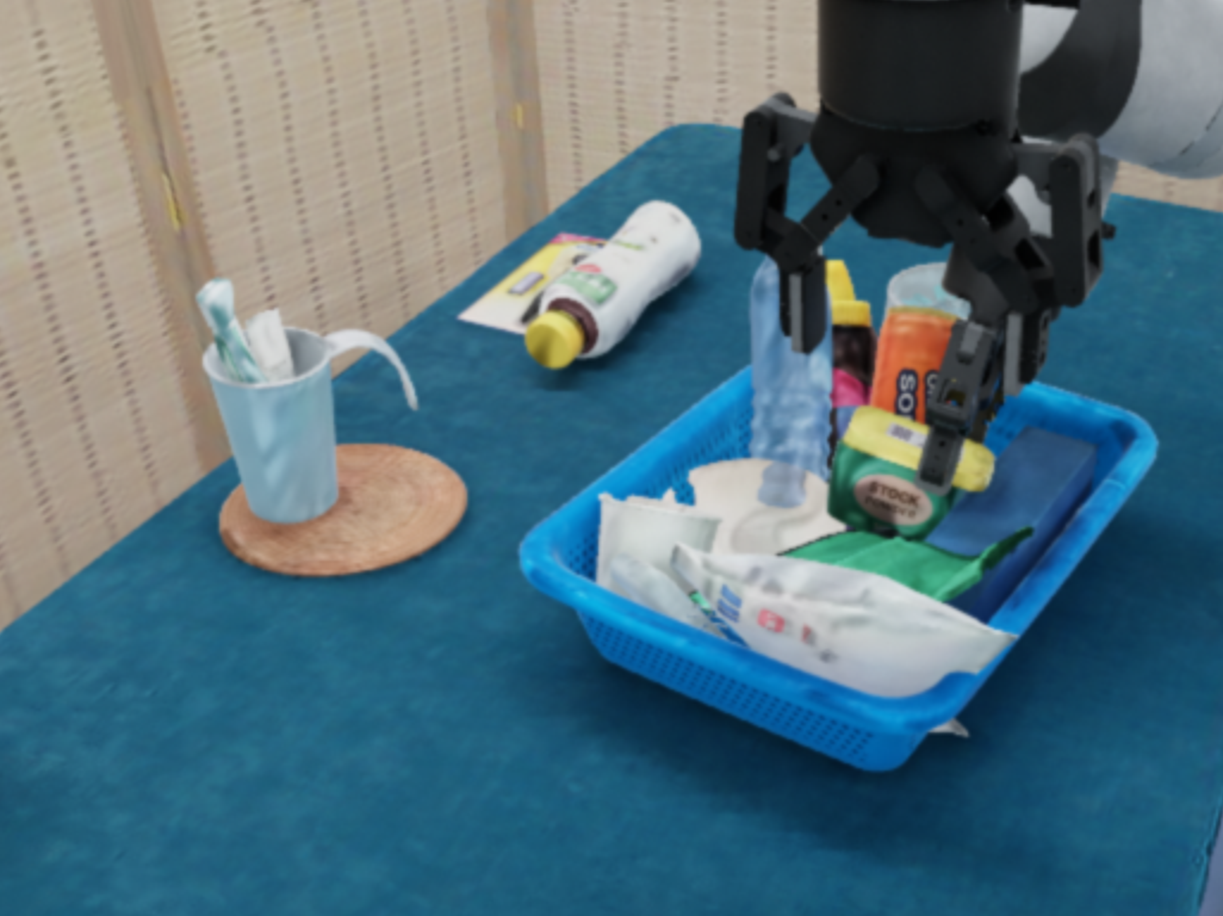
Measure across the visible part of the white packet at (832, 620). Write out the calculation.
Real size: about 17.3 cm
Opposite edges: (669, 566), (982, 670)
Size in the image = sqrt((982 - 669)^2 + (670 - 566)^2) = 330 px
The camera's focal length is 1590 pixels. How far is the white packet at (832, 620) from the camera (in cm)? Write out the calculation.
Depth = focal length * real size / size in the image = 1590 * 17.3 / 330 = 83.4 cm
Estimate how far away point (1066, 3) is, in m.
0.610
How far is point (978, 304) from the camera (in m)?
0.941
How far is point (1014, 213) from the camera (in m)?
0.621
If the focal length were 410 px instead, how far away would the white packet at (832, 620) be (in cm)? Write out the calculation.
Depth = focal length * real size / size in the image = 410 * 17.3 / 330 = 21.5 cm
